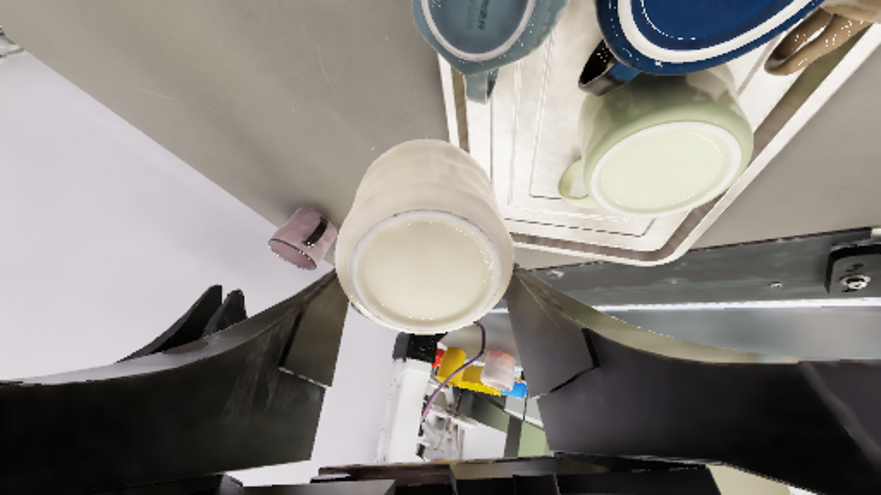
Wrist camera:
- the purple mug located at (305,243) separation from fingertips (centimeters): 36.7
